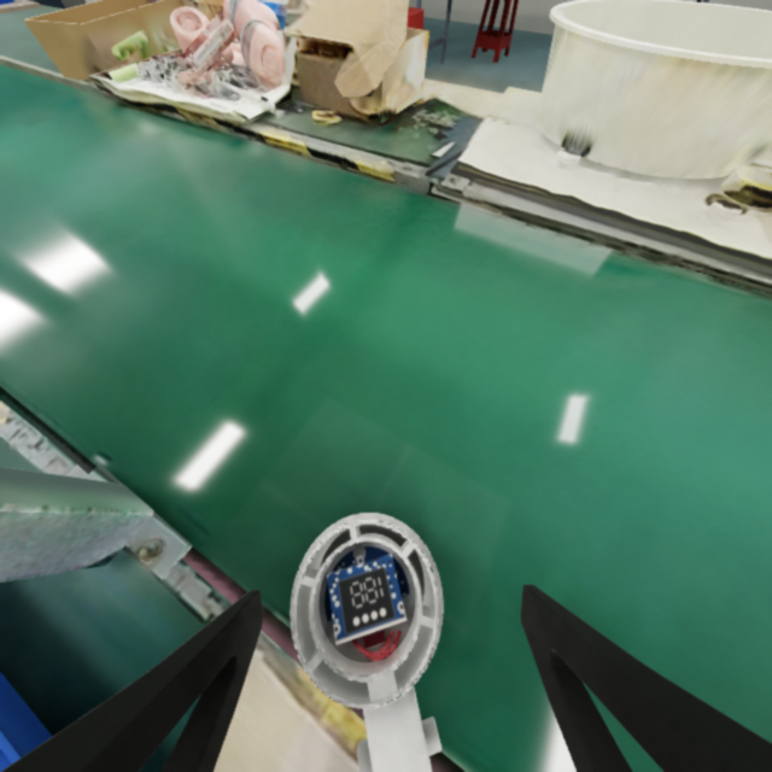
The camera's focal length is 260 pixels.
closer object to fingertips point (338, 334) vs the grey metal post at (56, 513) - The grey metal post
the white module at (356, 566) from fingertips, gripper axes - Left 13 millimeters; up 1 millimeter; forward 14 millimeters
point (474, 169) vertical displacement from gripper boresight, wrist camera - Up 297 millimeters
